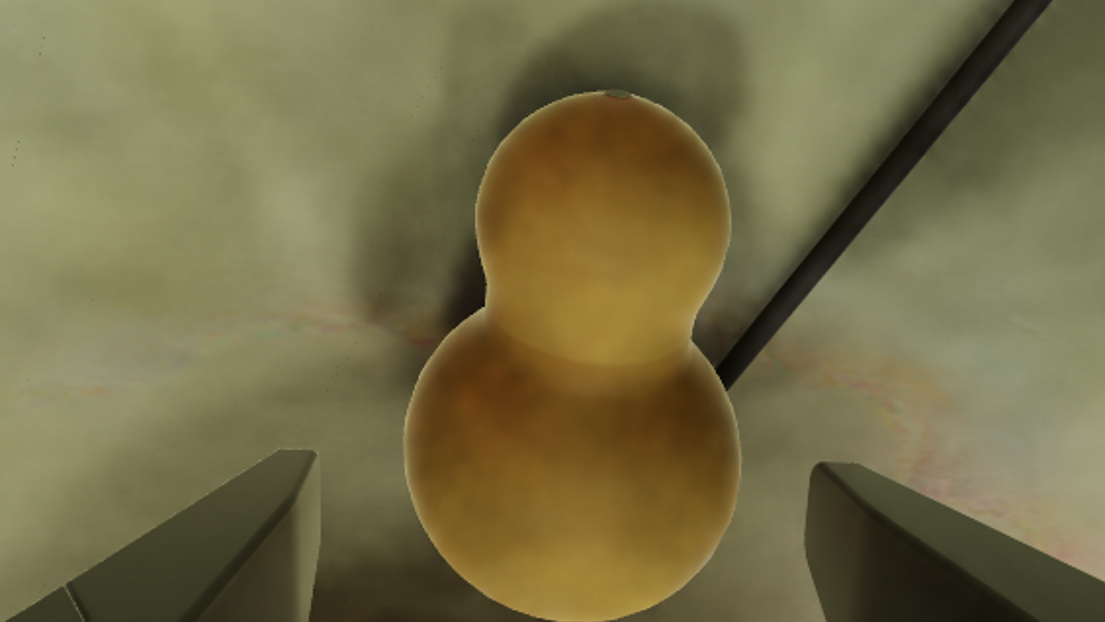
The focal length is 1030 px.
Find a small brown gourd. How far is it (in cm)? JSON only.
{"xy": [544, 409], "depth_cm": 9.4}
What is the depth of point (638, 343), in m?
0.092
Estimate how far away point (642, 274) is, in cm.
8.7
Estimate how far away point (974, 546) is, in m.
0.080
